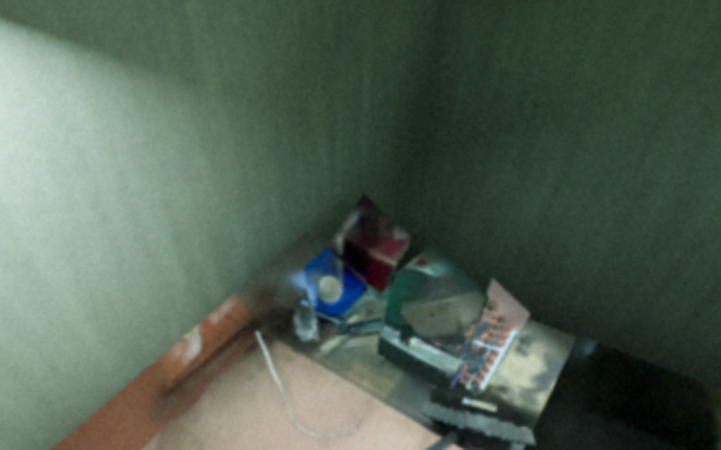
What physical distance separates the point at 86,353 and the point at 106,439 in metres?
0.307

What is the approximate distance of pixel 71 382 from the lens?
120.5 cm

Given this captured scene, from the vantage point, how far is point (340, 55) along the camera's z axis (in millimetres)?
2066

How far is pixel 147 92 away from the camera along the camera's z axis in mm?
1253

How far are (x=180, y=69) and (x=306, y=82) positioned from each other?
64.8 cm

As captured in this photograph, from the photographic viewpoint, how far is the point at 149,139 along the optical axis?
1.290 metres

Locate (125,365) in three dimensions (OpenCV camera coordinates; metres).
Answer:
(-0.876, 0.508, 1.395)

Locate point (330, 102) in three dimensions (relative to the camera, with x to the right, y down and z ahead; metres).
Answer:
(-0.199, -0.489, 2.104)

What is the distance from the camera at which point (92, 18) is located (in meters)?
1.076

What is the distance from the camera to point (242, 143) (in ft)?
5.451

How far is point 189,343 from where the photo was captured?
5.276 ft

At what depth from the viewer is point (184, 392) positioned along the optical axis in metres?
1.419

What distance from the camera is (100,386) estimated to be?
1313 millimetres

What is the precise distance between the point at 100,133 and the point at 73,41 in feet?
0.692

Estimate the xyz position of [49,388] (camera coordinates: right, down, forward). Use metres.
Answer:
(-0.990, 0.505, 1.139)
